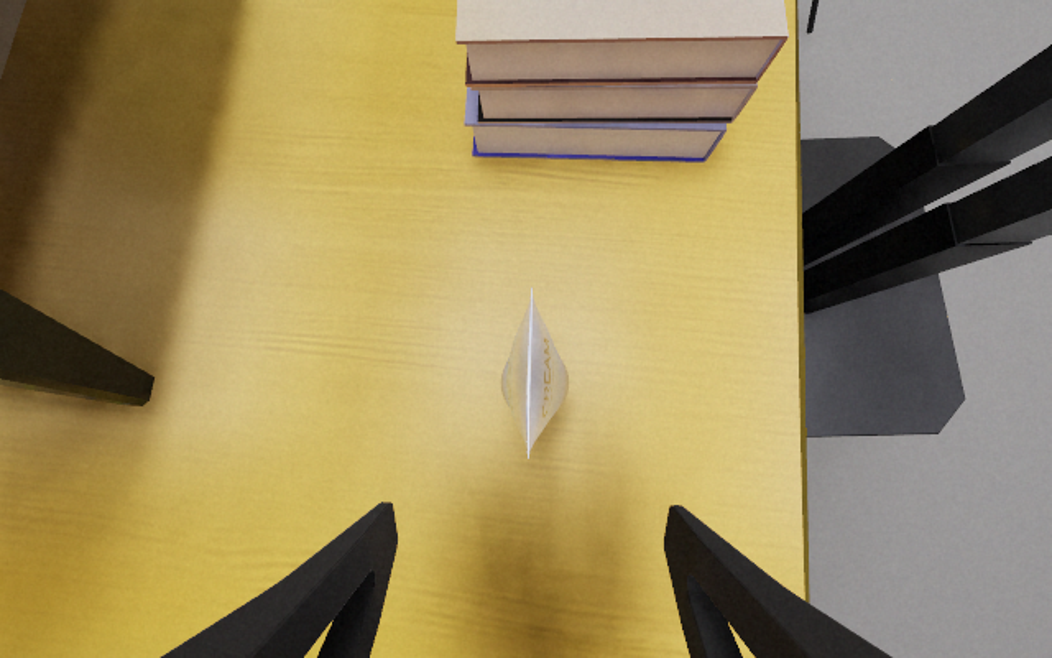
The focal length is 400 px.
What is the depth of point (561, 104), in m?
0.237
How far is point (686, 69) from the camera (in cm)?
21.2
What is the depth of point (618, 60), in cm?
20.6
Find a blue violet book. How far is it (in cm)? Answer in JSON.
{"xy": [512, 142], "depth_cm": 27.1}
